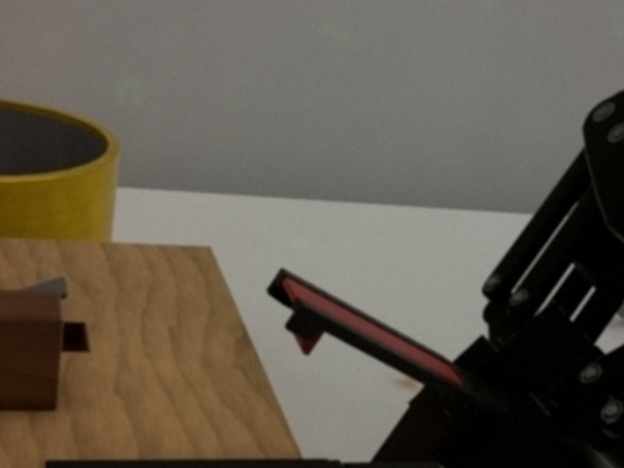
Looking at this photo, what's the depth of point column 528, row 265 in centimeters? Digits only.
23.9

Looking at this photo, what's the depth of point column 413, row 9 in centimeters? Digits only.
55.1

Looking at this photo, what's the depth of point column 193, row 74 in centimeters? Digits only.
54.3

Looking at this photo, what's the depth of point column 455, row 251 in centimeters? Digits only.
52.4

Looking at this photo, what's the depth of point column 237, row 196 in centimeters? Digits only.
55.5

